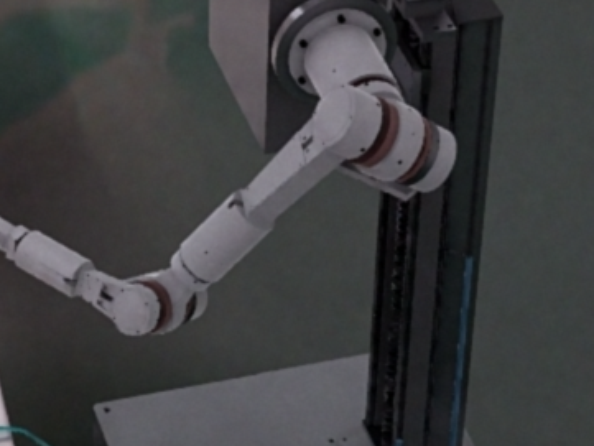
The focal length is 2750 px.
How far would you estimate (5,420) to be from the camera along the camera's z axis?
3835 millimetres

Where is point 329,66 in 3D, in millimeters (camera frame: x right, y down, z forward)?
(42, -198, 3486)

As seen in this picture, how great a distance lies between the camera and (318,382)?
176.75 inches

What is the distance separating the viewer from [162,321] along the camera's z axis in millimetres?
3544

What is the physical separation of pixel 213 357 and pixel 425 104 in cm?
143.5

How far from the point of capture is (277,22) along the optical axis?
11.682ft

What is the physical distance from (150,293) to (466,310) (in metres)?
0.670

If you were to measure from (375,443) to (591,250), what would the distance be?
125.6cm

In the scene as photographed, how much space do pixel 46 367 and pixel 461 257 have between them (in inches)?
50.89

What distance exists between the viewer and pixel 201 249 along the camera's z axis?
11.439 ft

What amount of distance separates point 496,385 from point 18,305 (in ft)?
3.026

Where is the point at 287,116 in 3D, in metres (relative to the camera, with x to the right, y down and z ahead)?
(-0.013, -0.142, 3.659)

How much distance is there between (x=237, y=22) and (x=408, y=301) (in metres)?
0.557

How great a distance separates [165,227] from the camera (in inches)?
214.41

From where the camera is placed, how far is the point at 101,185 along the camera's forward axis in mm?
5550

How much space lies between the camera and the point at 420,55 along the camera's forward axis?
388.9 cm

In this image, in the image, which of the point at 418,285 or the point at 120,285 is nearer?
the point at 120,285

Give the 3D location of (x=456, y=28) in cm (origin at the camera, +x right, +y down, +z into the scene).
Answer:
(21.8, -26.5, 377.0)

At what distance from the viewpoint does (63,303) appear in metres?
5.251
